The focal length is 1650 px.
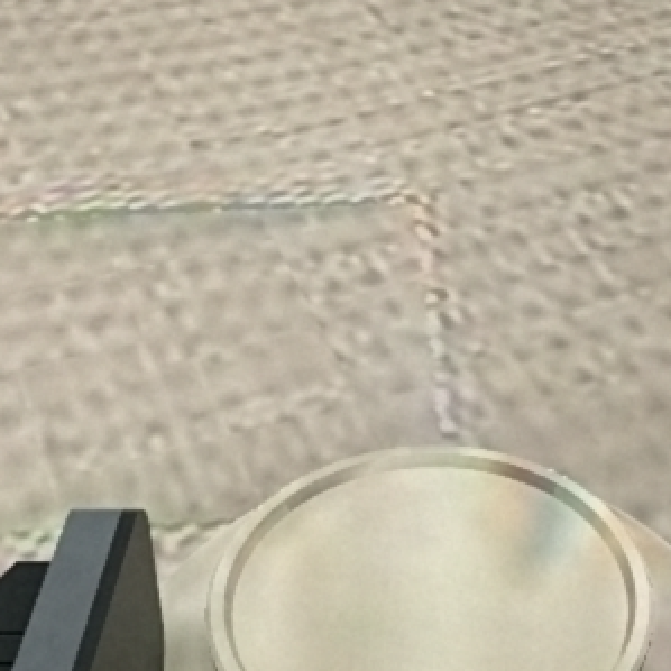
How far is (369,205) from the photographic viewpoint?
0.348m

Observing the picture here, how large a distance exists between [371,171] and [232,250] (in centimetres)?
4.0

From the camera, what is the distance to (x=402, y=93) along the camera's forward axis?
38.5 centimetres

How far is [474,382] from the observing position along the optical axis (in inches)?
11.80

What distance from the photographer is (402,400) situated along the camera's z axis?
297mm

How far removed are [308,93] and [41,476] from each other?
13.6 cm

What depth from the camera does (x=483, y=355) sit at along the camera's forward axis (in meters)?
0.306

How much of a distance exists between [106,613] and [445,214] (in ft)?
0.688

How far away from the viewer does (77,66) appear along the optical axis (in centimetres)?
40.1

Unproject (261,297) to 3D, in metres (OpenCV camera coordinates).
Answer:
(-0.014, -0.007, 0.324)

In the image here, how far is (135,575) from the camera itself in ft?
0.515

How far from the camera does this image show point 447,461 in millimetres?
194

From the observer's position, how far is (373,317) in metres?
0.317

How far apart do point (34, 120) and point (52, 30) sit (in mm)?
43

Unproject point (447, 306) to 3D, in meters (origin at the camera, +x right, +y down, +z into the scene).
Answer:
(0.022, -0.006, 0.319)

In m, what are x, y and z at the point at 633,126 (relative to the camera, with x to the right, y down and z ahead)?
(0.067, -0.047, 0.369)
